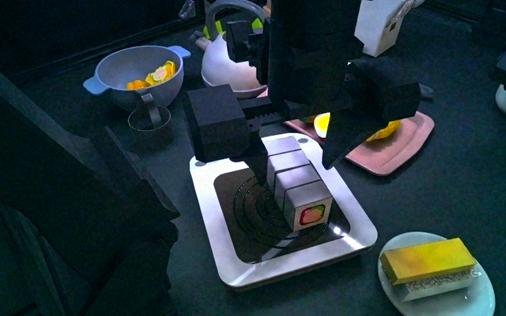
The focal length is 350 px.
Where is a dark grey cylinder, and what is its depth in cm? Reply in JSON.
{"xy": [140, 118], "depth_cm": 47.8}
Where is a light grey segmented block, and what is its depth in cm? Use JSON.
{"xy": [283, 161], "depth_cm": 34.3}
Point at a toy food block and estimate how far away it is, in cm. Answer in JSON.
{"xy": [410, 289], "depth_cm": 29.5}
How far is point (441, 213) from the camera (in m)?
0.390
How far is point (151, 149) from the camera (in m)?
0.458
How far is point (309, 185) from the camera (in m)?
0.321
